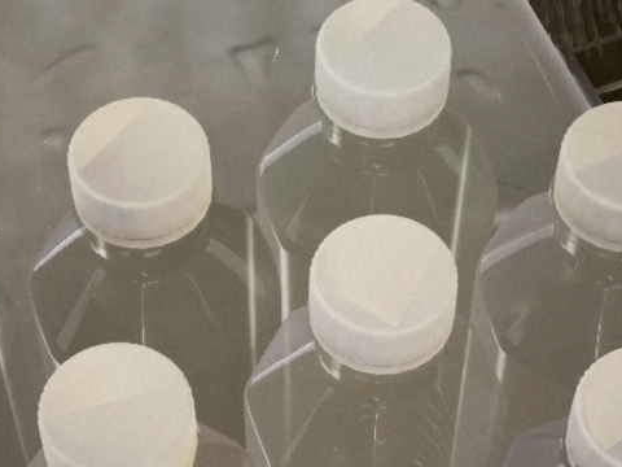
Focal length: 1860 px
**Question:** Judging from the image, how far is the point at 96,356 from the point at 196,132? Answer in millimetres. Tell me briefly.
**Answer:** The distance is about 57 millimeters.

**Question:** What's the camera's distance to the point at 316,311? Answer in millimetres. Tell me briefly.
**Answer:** Maybe 367 millimeters.

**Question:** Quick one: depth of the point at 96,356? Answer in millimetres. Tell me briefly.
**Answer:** The point at 96,356 sits about 355 millimeters away.

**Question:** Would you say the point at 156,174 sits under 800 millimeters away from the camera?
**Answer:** Yes

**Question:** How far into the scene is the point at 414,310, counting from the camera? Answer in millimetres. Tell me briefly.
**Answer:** Roughly 361 millimeters.

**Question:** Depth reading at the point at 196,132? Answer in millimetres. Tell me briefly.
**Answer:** I'd say 386 millimeters.

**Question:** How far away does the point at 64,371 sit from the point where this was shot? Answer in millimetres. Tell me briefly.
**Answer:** About 353 millimeters.

